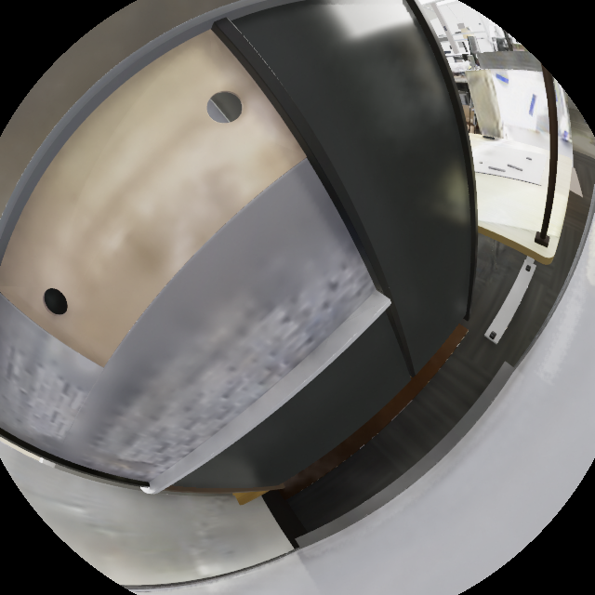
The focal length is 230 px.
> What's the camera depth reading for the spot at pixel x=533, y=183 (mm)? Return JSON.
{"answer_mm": 383}
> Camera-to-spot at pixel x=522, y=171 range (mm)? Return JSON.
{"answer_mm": 422}
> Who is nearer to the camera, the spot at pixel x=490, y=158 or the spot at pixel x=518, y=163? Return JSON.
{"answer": "spot at pixel x=518, y=163"}
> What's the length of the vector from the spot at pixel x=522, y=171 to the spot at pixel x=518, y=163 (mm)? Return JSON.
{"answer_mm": 64}
